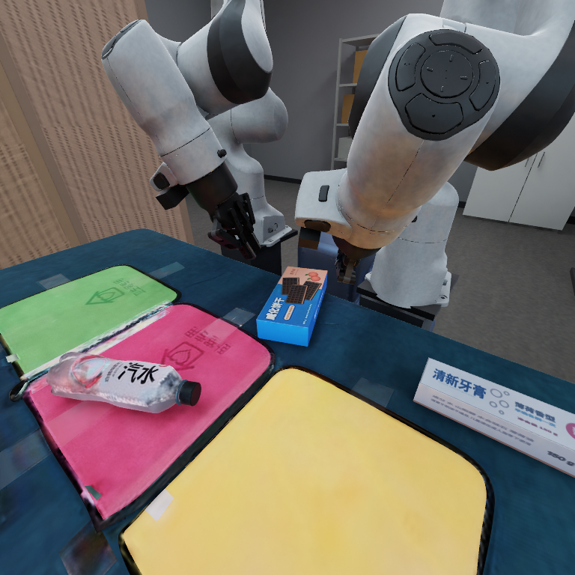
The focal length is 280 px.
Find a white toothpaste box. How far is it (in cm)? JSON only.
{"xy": [552, 446], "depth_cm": 31.7}
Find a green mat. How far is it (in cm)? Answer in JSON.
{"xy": [55, 329], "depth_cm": 54.9}
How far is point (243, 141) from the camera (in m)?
0.73
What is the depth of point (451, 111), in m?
0.17
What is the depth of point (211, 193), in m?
0.43
